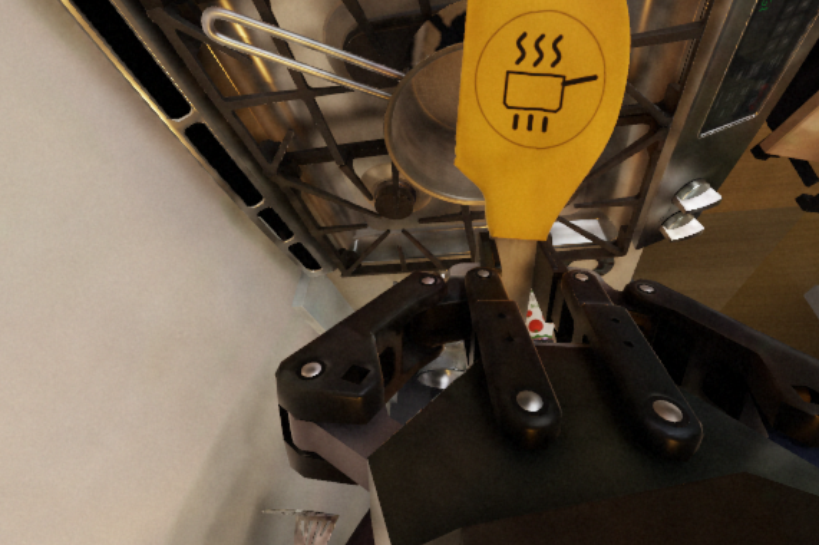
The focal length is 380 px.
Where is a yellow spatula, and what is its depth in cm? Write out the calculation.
Location: (548, 38)
Edge pixels: (457, 117), (612, 130)
Size in the image = sqrt((612 - 457)^2 + (130 - 117)^2) = 156 px
Physical size: about 6.0 cm
Depth = focal length * physical size / size in the image = 380 * 6.0 / 156 = 14.6 cm
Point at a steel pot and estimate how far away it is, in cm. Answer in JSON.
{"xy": [419, 122], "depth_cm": 41.8}
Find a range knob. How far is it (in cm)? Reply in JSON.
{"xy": [700, 194], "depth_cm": 54.0}
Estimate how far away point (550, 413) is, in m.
0.07
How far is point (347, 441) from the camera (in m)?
0.08
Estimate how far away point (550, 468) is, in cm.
6.6
